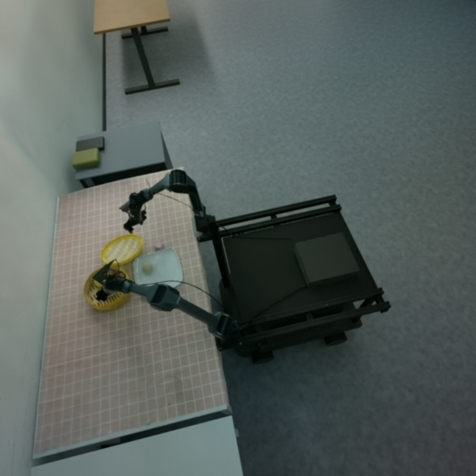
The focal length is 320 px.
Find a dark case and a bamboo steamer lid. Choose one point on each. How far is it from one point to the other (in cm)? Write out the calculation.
Dark case: pixel (97, 144), depth ≈ 220.0 cm
Bamboo steamer lid: pixel (123, 255), depth ≈ 170.8 cm
Offset across the image ≈ 80.8 cm
Depth offset = 220.0 − 170.8 = 49.2 cm
Total distance = √(offset across the image² + depth offset²) = √(80.8² + 49.2²) = 94.6 cm
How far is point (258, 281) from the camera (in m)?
1.650
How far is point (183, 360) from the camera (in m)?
1.438
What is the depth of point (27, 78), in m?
1.976
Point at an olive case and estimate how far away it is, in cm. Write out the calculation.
Position in the image: (80, 160)
Opposite edges: (72, 161), (99, 156)
Span in the image = √((99 − 72)² + (161 − 156)²) = 27 px
Physical span ≈ 17.3 cm
Depth = focal length × physical span / span in the image = 320 × 17.3 / 27 = 205.0 cm
